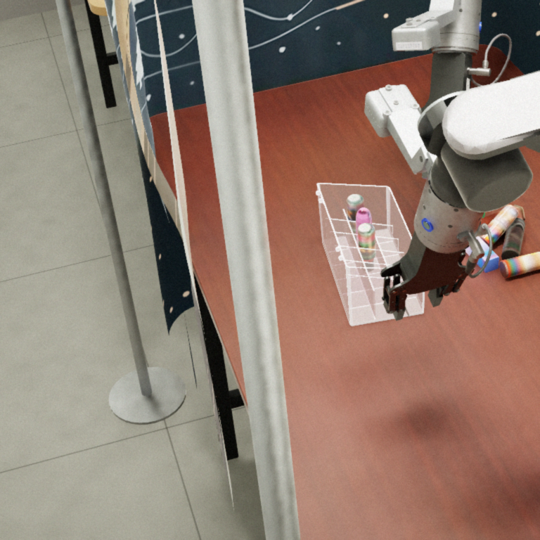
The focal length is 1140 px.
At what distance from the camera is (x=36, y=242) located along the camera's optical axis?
2798mm

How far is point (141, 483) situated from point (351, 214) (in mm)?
933

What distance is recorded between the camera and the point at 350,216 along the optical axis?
4.780 ft

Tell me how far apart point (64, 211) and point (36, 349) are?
508mm

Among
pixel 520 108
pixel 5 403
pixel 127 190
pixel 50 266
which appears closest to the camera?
pixel 520 108

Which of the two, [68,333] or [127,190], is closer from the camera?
[68,333]

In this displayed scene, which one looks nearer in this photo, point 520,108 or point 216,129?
point 216,129

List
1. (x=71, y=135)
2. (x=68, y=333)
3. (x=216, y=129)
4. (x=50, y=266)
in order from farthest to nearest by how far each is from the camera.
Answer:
1. (x=71, y=135)
2. (x=50, y=266)
3. (x=68, y=333)
4. (x=216, y=129)

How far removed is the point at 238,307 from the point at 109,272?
2128 millimetres

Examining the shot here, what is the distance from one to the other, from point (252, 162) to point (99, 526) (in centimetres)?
168.5

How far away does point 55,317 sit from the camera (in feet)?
8.444

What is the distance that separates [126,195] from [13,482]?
3.105 ft

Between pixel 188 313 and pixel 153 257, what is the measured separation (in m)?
0.230

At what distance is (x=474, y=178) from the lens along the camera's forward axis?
912mm

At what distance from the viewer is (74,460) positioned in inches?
87.92

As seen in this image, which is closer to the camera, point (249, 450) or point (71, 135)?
point (249, 450)

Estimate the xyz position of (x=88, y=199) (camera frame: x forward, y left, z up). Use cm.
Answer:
(292.5, 46.4, 18.1)

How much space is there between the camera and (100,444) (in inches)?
89.00

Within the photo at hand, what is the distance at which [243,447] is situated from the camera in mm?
2223

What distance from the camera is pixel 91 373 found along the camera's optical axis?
2421 mm

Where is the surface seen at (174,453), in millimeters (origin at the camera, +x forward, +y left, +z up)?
(2226, 187, -359)

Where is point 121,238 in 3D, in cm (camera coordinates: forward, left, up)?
(278.2, 36.1, 7.6)

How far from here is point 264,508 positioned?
2.266 feet
